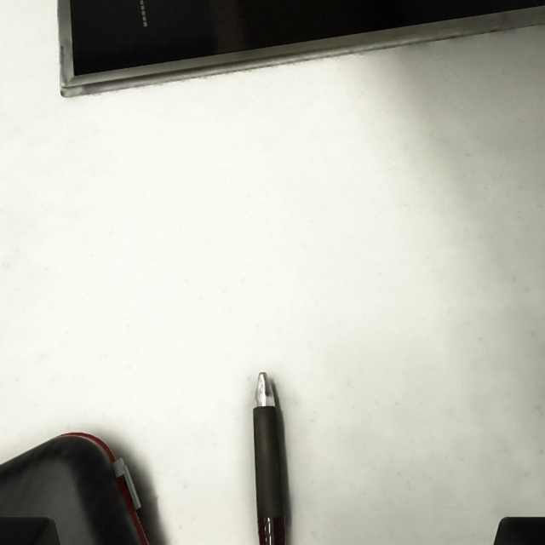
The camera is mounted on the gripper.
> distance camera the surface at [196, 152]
Its depth is about 28.1 cm.
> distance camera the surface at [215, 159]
Its depth is about 27.9 cm.
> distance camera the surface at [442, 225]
Its depth is about 26.0 cm.
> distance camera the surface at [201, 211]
Its depth is about 26.4 cm.
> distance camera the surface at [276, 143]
Its depth is about 28.4 cm.
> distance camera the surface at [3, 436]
Its depth is about 21.3 cm.
